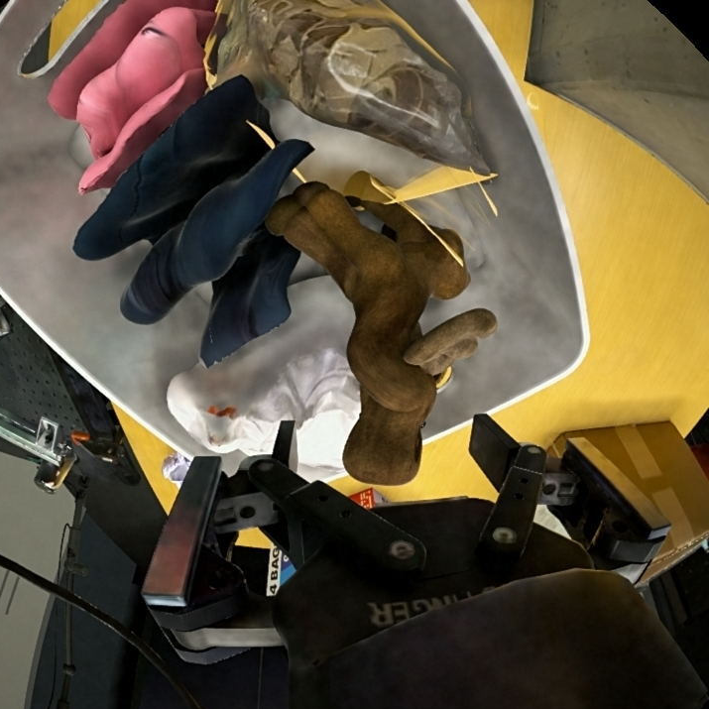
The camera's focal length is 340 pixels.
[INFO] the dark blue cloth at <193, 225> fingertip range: 14.9 centimetres.
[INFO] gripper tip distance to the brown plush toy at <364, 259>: 9.5 centimetres.
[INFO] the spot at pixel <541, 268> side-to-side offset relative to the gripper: 11.0 centimetres right.
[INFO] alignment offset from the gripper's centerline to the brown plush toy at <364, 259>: 0.6 centimetres left, 8.2 centimetres up.
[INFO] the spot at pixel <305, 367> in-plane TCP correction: 4.2 centimetres left, 1.1 centimetres up.
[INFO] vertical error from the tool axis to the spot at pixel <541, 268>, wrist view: 8.6 centimetres up.
